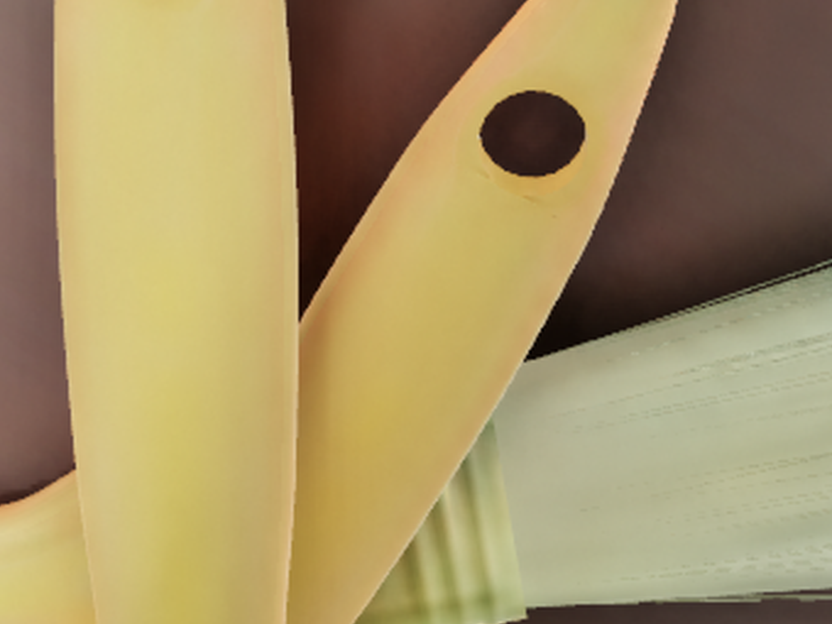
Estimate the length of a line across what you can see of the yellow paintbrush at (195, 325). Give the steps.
Real size ≈ 1.6 cm
Edges: (63, 329), (298, 322)
Size in the image = √((298 − 63)² + (329 − 322)²) = 235 px
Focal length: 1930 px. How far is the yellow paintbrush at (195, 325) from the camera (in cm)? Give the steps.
Depth = focal length × real size ÷ size in the image = 1930 × 1.6 ÷ 235 = 13.1 cm
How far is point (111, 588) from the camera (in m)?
0.135
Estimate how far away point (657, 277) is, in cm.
16.2
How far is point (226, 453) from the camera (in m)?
0.130
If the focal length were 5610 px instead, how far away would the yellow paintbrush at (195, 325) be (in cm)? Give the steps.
Depth = focal length × real size ÷ size in the image = 5610 × 1.6 ÷ 235 = 38.2 cm
